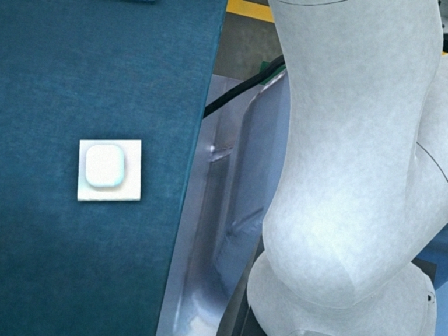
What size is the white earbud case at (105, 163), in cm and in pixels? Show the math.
Actual size ≈ 5.2 cm
Endpoints: (105, 145), (105, 186)
Size in pixels = 186 − 145 = 41 px
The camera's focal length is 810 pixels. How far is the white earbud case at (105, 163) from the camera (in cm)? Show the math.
Depth = focal length × actual size ÷ size in pixels = 810 × 5.2 ÷ 41 = 102.7 cm
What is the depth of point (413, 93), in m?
0.55
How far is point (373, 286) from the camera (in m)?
0.60
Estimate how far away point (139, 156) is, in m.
1.01
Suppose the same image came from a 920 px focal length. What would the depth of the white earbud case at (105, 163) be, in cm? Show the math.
Depth = focal length × actual size ÷ size in pixels = 920 × 5.2 ÷ 41 = 116.7 cm
